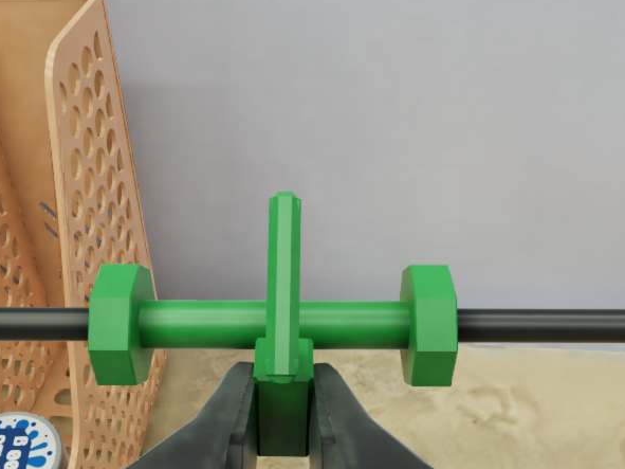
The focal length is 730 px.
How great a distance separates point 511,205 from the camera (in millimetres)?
524

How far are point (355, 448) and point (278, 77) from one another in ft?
1.309

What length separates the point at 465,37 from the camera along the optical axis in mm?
451

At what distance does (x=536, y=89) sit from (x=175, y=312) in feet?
1.253

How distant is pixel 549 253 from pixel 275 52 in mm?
253

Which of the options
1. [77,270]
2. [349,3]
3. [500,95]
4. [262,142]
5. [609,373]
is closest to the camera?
[77,270]

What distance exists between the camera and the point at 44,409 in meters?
0.499

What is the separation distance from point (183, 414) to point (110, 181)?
0.171 metres

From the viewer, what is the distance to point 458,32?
17.69 inches

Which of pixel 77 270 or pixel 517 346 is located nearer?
pixel 77 270

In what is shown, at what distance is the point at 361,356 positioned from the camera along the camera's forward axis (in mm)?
548

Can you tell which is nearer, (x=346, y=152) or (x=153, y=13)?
(x=153, y=13)

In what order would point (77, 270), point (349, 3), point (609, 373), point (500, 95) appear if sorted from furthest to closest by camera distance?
point (609, 373) > point (500, 95) > point (349, 3) > point (77, 270)

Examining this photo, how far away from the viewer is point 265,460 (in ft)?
1.556

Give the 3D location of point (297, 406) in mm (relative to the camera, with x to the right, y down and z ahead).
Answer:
(-3, 32, 135)

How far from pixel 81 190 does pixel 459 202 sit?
27.6 centimetres

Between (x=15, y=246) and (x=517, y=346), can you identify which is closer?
(x=15, y=246)

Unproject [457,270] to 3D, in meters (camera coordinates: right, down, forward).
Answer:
(0.112, 0.028, 0.563)

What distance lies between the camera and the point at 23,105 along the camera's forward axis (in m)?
0.420

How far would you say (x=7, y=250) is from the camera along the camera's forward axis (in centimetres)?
44.9

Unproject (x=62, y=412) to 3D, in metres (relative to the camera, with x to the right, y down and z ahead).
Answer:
(-0.172, 0.123, 0.497)

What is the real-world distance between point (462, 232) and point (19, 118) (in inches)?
12.31

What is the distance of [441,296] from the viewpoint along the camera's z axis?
0.139 meters
